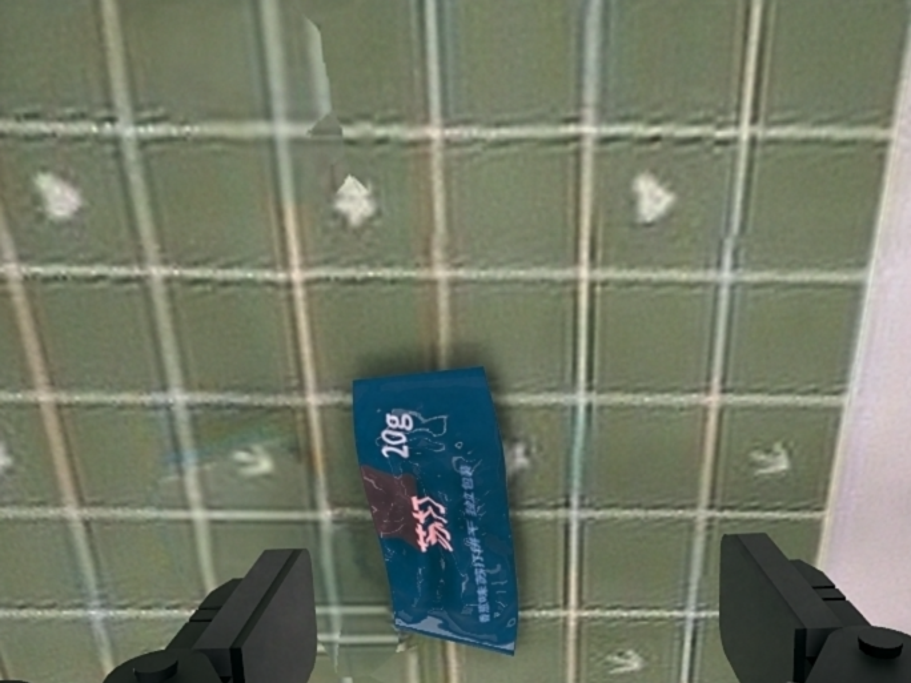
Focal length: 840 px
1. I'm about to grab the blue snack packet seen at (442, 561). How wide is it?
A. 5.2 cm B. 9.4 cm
A.
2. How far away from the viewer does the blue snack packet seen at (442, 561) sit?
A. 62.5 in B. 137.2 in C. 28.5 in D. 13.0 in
D.
